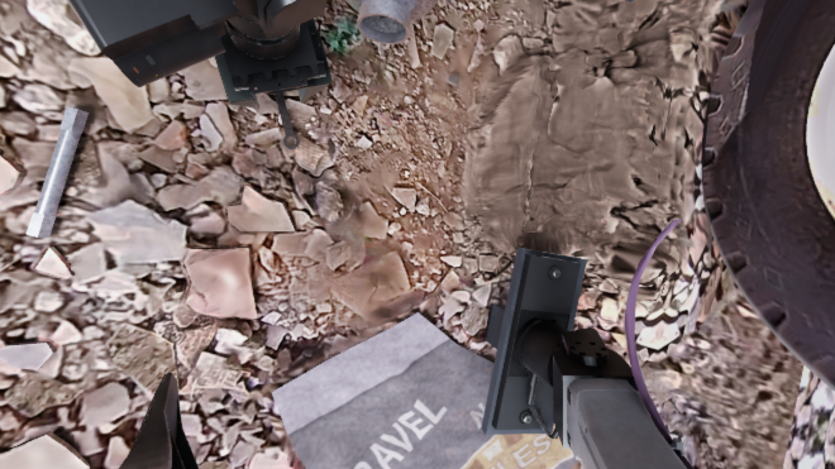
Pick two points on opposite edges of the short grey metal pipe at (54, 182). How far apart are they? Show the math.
Real size ≈ 12.8 cm
Opposite edges: (37, 237), (78, 108)
Apparent size = √((78 - 37)² + (237 - 108)²) = 135 px
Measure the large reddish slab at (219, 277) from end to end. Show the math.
Real size ≈ 7.6 cm
Opposite edges: (218, 247), (221, 315)
Apparent size = √((221 - 218)² + (315 - 247)²) = 68 px
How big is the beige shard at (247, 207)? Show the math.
Real size ≈ 6.1 cm
Opposite edges: (226, 207), (285, 207)
Apparent size = 285 - 226 = 59 px
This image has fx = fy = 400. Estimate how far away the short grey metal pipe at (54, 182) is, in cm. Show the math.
Distance from the camera = focal length × real size / apparent size = 400 × 12.8 / 135 = 37.9 cm
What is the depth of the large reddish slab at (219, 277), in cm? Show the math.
Distance from the camera = focal length × real size / apparent size = 400 × 7.6 / 68 = 44.7 cm
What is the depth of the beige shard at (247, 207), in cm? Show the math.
Distance from the camera = focal length × real size / apparent size = 400 × 6.1 / 59 = 41.4 cm
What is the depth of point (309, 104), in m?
0.47
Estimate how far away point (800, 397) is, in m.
0.84
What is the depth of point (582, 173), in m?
0.54
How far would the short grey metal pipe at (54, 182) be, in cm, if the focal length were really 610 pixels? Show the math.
Distance from the camera = focal length × real size / apparent size = 610 × 12.8 / 135 = 57.8 cm
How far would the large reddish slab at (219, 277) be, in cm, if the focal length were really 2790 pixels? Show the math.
Distance from the camera = focal length × real size / apparent size = 2790 × 7.6 / 68 = 311.8 cm
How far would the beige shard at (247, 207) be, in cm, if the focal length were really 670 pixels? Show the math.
Distance from the camera = focal length × real size / apparent size = 670 × 6.1 / 59 = 69.3 cm
